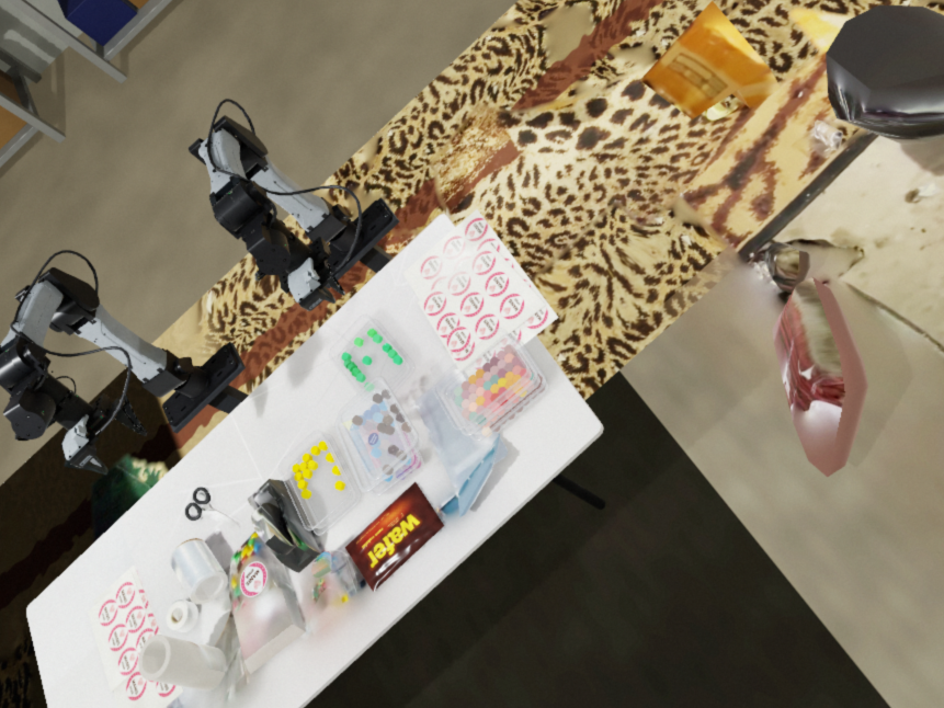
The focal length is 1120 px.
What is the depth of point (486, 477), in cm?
192.8
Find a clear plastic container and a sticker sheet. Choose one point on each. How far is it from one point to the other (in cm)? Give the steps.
Clear plastic container: at (501, 373), depth ≈ 197.7 cm
Sticker sheet: at (120, 617), depth ≈ 225.1 cm
Offset in the image plane ≈ 92.9 cm
Depth offset = 225.1 - 197.7 = 27.4 cm
Straight-line distance = √(offset in the image plane² + depth offset²) = √(92.9² + 27.4²) = 96.9 cm
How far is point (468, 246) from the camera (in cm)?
223.4
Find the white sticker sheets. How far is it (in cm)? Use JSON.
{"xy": [468, 243], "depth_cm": 223.7}
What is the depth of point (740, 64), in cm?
243.2
